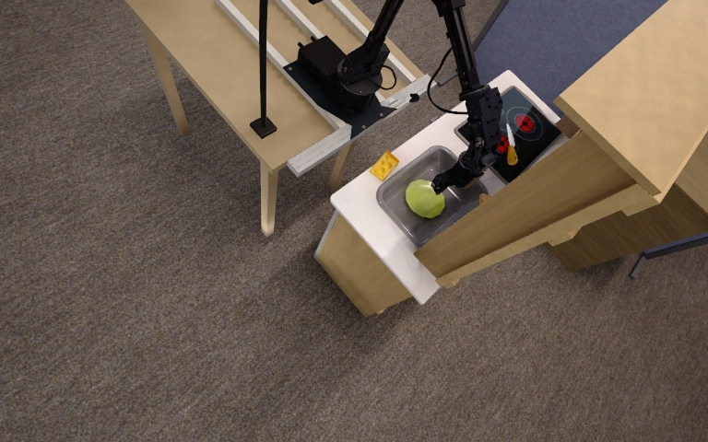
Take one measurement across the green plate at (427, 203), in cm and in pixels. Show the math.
Real size ~ 10.0 cm
Edges: (409, 184), (439, 214)
Apparent size = sqrt((439 - 409)**2 + (214 - 184)**2) = 42 px
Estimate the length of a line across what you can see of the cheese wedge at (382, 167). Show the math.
Real size ~ 5.8 cm
Edges: (376, 176), (393, 155)
Apparent size = sqrt((393 - 376)**2 + (176 - 155)**2) = 27 px
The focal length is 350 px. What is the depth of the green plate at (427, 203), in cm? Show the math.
Distance = focal length * real size / apparent size = 350 * 10.0 / 42 = 83.3 cm
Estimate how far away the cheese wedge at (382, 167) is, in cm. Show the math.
Distance = focal length * real size / apparent size = 350 * 5.8 / 27 = 75.2 cm
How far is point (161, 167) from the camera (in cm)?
122.8
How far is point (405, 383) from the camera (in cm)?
115.2
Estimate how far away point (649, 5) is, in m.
1.099
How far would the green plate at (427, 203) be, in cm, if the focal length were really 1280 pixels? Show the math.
Distance = focal length * real size / apparent size = 1280 * 10.0 / 42 = 304.8 cm
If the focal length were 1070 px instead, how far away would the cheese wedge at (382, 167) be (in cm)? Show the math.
Distance = focal length * real size / apparent size = 1070 * 5.8 / 27 = 229.9 cm
